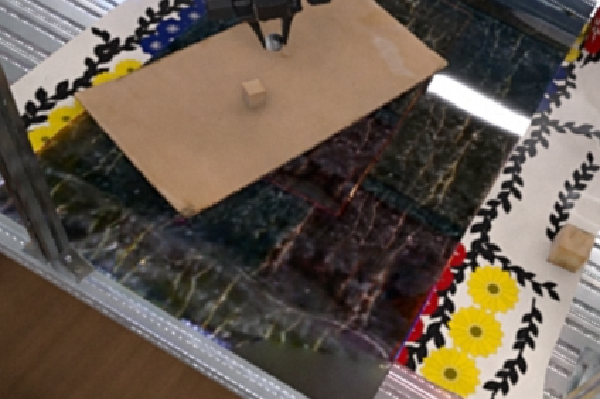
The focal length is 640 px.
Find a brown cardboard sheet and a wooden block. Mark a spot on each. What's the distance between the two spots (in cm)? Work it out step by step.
Brown cardboard sheet: at (186, 157), depth ≈ 98.5 cm
Wooden block: at (579, 244), depth ≈ 99.3 cm
Offset across the image ≈ 61.8 cm
Depth offset = 99.3 − 98.5 = 0.8 cm
Distance = √(offset across the image² + depth offset²) = √(61.8² + 0.8²) = 61.8 cm
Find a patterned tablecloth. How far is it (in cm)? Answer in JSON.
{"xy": [467, 348], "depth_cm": 91.9}
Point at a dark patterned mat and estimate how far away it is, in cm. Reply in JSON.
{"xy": [249, 259], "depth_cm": 92.5}
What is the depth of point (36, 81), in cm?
101.8
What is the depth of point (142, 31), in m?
1.115
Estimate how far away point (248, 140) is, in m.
1.027
